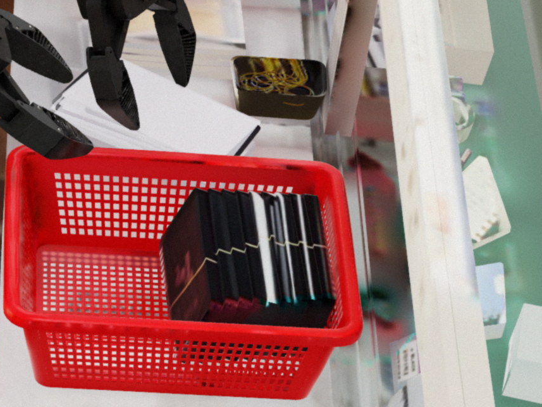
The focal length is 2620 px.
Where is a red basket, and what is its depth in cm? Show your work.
Position in the image: (27, 212)
Edge pixels: (3, 263), (357, 282)
Apparent size = √((357 - 3)² + (282 - 263)²) = 355 px
Physical size ≈ 31.3 cm
Depth = focal length · physical size / apparent size = 2620 · 31.3 / 355 = 231.0 cm
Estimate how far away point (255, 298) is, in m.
2.32
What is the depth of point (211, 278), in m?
2.34
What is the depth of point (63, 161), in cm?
241.9
